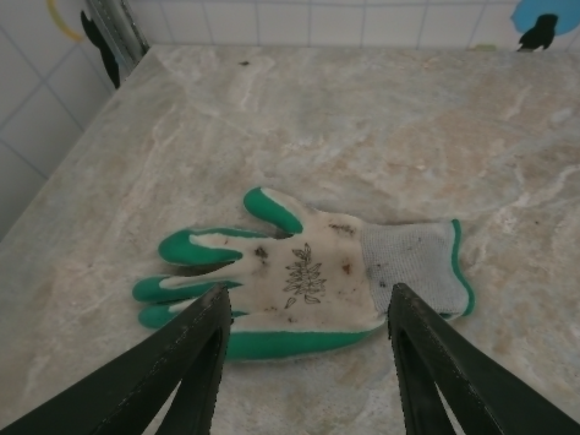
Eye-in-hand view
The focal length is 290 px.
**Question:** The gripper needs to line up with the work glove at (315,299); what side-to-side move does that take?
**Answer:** Right 0.001 m

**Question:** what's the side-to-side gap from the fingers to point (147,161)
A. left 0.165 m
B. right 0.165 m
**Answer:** A

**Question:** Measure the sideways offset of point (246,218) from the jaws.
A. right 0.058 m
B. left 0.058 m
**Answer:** B

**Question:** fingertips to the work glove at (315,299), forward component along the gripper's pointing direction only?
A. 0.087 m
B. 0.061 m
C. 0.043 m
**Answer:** B

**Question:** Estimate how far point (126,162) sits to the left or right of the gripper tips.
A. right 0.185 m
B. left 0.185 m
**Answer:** B

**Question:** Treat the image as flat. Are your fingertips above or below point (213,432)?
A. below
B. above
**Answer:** B

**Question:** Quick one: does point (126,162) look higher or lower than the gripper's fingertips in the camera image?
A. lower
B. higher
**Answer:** B

